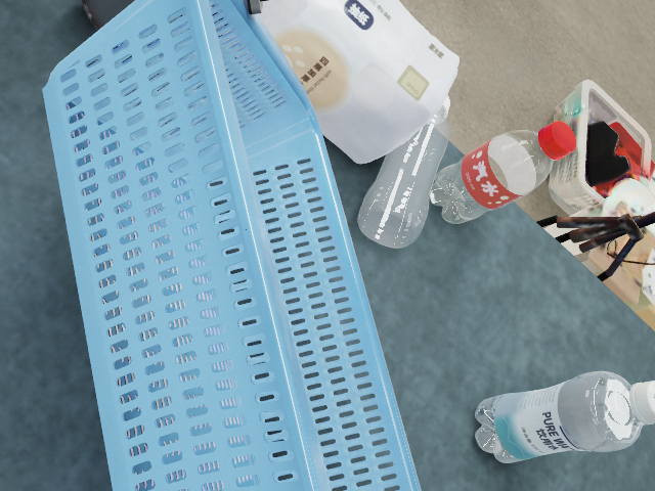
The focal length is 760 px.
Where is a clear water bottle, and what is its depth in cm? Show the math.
Pixel: (573, 404)
Endpoints: (554, 385), (562, 451)
Apparent size = √((562 − 554)² + (451 − 385)²) = 66 px
True size ≈ 5.1 cm
Depth = focal length × true size / apparent size = 760 × 5.1 / 66 = 58.7 cm
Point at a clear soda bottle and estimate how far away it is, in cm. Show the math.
Pixel: (512, 153)
Endpoints: (473, 149), (506, 204)
Apparent size = √((506 − 473)² + (204 − 149)²) = 64 px
True size ≈ 5.8 cm
Depth = focal length × true size / apparent size = 760 × 5.8 / 64 = 68.9 cm
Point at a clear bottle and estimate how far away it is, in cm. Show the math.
Pixel: (412, 176)
Endpoints: (382, 164), (432, 183)
Apparent size = √((432 − 382)² + (183 − 164)²) = 53 px
True size ≈ 4.8 cm
Depth = focal length × true size / apparent size = 760 × 4.8 / 53 = 68.8 cm
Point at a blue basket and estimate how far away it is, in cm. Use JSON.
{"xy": [269, 139], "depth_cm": 55.5}
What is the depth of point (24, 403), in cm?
48.8
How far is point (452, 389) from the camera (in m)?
0.672
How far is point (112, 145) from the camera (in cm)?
43.5
